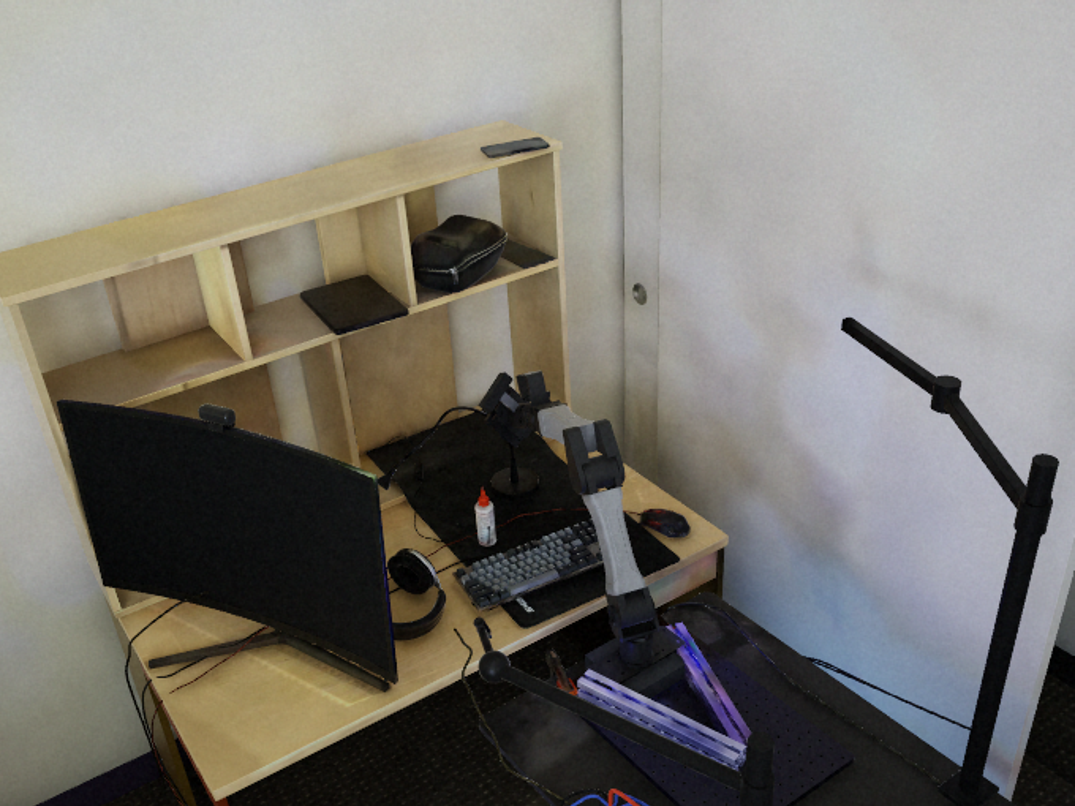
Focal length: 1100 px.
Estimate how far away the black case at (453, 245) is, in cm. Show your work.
Real size ≈ 16.4 cm
Edges: (441, 223), (475, 282)
Size in pixels = sqrt((475 - 441)^2 + (282 - 223)^2) = 68 px
Distance = focal length * real size / size in pixels = 1100 * 16.4 / 68 = 265.3 cm
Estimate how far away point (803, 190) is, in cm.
235.2
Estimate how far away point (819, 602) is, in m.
2.790
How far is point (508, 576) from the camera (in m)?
2.356
